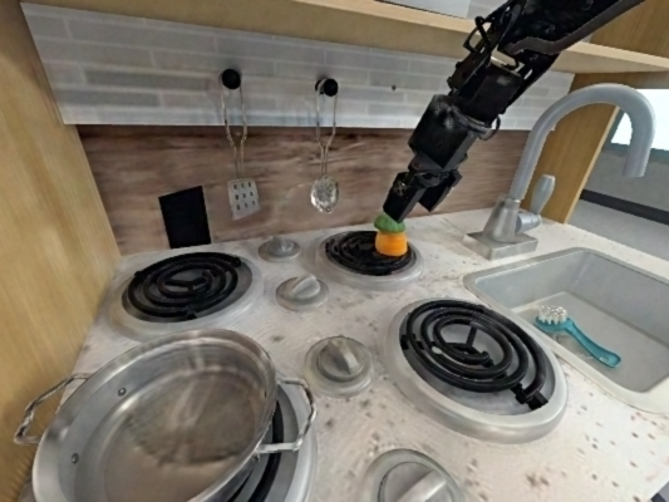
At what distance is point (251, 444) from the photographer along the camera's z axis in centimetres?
12.8

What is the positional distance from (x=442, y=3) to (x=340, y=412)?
0.991 feet

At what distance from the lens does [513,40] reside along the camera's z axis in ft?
0.649

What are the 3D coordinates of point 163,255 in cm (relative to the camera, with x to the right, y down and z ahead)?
(-20.7, 0.5, 35.9)

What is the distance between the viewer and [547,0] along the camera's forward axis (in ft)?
0.529

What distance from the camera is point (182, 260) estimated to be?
315 millimetres

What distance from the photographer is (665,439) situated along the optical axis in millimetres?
183

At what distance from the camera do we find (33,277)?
18.6 centimetres

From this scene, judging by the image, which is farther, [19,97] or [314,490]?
[19,97]

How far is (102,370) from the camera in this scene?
0.510ft

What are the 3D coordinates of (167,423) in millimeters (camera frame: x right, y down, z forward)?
(-92, 95, 162)

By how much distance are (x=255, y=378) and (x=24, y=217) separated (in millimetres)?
177

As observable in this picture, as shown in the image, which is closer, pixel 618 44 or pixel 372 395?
pixel 372 395

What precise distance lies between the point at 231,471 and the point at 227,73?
29.1 centimetres

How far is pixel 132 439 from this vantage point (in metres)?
0.155

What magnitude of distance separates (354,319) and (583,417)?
17.6cm

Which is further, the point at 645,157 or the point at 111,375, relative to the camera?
the point at 645,157

